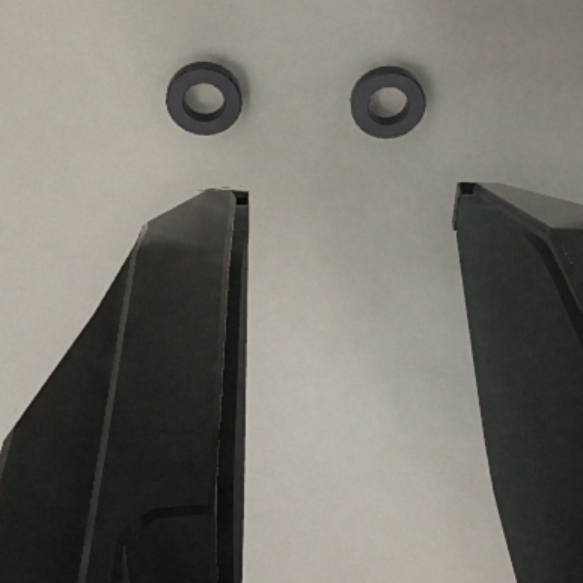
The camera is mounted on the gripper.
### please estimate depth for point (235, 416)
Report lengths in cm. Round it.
6 cm or so.

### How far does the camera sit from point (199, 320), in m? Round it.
Its depth is about 0.07 m.

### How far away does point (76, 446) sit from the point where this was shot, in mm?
Close to 70 mm.

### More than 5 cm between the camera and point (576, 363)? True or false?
True

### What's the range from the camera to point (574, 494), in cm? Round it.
Depth: 7 cm.

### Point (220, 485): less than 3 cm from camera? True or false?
False

